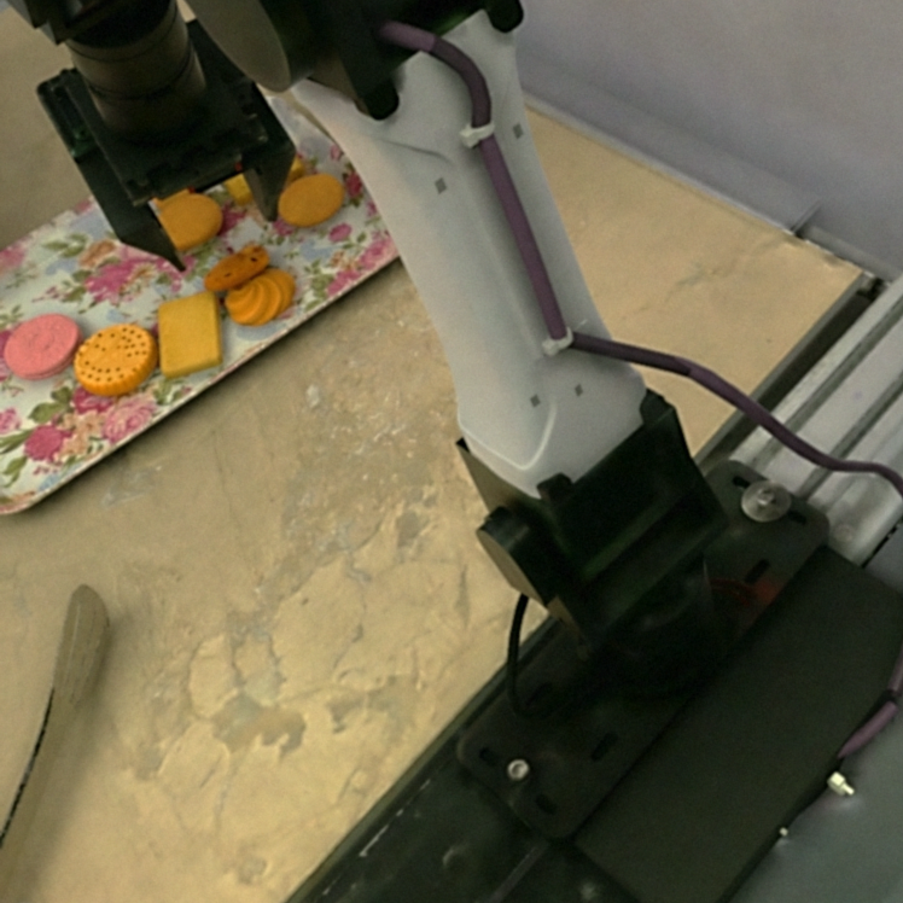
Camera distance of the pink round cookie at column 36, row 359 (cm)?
86.8
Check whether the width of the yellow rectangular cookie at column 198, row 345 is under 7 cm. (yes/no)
Yes
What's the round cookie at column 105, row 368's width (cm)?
4.8
